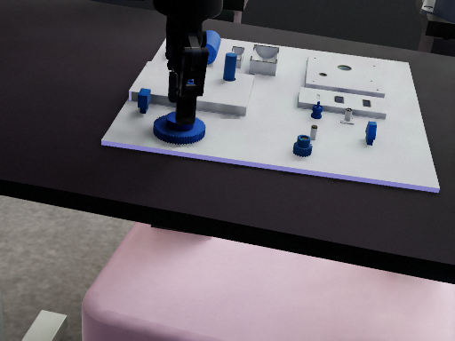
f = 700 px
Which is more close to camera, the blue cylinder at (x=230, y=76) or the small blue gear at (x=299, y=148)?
the small blue gear

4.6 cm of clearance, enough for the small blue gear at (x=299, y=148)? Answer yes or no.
yes

